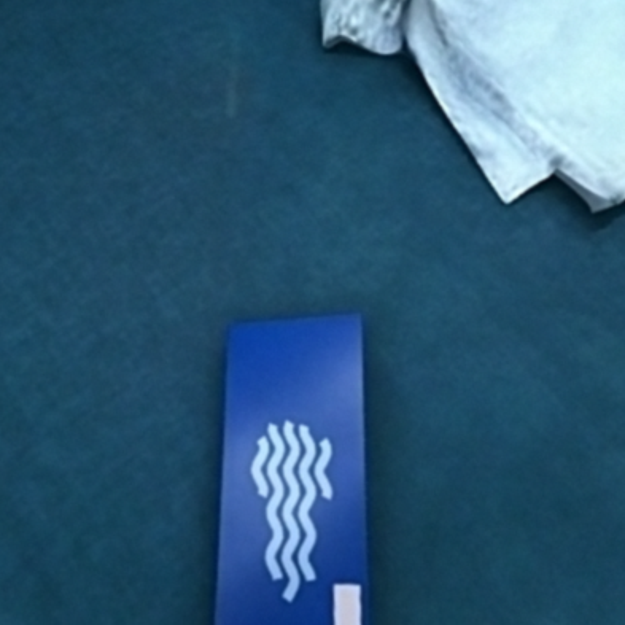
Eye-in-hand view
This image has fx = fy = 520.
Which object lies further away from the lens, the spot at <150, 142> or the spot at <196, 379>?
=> spot at <150, 142>
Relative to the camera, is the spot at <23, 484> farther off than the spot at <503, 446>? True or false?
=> false
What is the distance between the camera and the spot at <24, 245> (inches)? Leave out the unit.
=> 9.3
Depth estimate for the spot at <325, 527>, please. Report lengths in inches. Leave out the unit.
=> 6.9
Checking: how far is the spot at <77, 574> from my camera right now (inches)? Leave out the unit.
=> 6.8
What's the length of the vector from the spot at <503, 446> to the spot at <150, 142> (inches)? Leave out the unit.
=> 8.6
